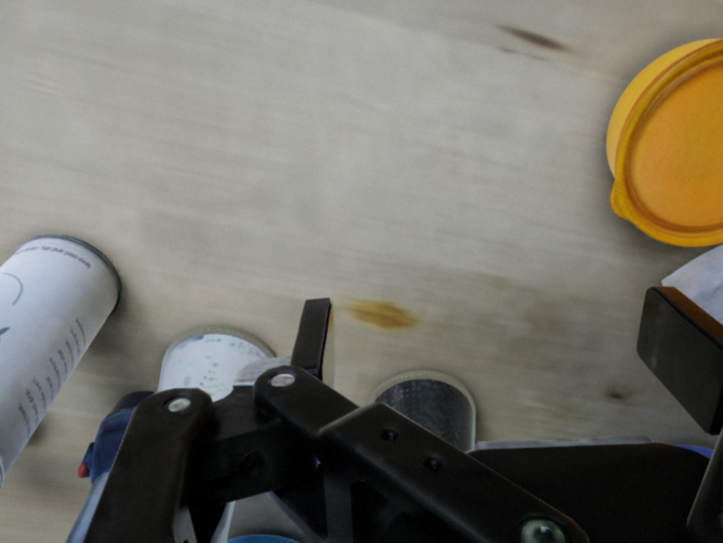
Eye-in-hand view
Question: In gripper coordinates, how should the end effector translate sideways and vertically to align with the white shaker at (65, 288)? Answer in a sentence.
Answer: In the gripper's own frame, pointing the fingers straight at the white shaker at (65, 288) calls for a shift of 0.157 m to the left and 0.023 m down.

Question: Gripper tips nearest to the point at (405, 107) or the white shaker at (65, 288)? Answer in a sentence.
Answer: Closer one's the point at (405, 107).

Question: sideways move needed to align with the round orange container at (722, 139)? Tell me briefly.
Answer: Approximately 0.099 m to the right.

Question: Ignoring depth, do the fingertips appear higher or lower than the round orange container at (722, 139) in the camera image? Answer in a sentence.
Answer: In the camera image, the fingertips appear lower than the round orange container at (722, 139).

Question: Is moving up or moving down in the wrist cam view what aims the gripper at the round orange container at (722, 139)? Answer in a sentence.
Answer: Move the hand up.

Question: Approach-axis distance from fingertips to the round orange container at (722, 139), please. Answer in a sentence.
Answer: It's 0.056 m.

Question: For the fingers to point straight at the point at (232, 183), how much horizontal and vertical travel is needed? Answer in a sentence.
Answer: Go 0.090 m to the left and 0.015 m up.

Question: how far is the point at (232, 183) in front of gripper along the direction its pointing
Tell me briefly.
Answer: Around 0.094 m to go.

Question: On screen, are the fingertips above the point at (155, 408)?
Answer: Yes.

